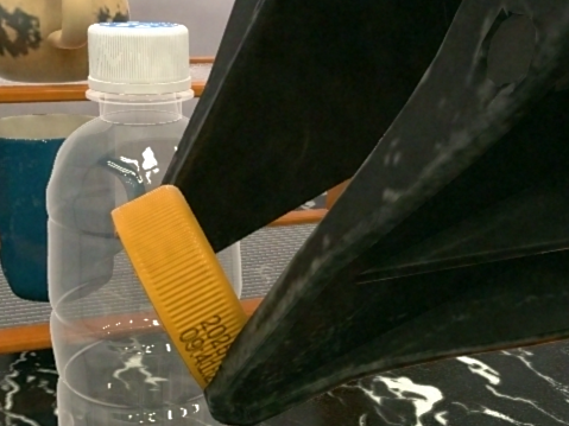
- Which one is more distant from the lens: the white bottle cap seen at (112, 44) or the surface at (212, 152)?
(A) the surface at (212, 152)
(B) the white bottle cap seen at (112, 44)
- B
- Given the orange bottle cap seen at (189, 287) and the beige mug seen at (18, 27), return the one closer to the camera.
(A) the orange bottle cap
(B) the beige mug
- A
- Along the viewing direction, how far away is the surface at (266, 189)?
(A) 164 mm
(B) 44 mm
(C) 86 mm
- A
